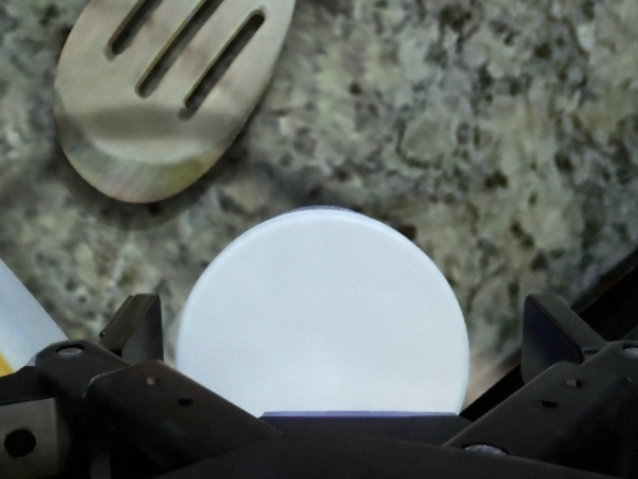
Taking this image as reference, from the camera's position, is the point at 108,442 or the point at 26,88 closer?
the point at 108,442

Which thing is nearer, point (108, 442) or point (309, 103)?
point (108, 442)

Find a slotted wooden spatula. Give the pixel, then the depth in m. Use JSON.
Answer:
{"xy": [93, 95], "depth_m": 0.221}

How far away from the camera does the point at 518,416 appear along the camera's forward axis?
0.09m

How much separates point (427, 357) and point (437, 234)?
0.09 m

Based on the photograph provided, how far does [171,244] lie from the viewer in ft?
0.77

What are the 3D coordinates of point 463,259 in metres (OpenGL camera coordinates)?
(0.048, -0.007, -0.238)

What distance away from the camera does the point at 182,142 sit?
0.22 metres

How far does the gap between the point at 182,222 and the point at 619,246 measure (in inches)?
5.72

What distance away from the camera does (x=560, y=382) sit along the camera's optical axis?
0.10 metres

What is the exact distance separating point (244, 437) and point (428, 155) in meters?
0.16

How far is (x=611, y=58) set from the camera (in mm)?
235

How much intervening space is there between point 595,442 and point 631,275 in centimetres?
16.2

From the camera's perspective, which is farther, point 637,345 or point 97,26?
point 97,26

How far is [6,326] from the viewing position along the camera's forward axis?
0.19 metres

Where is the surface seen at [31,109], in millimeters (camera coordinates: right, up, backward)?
(-94, 42, -232)

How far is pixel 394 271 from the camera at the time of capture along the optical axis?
154 millimetres

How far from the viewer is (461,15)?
23.3 cm
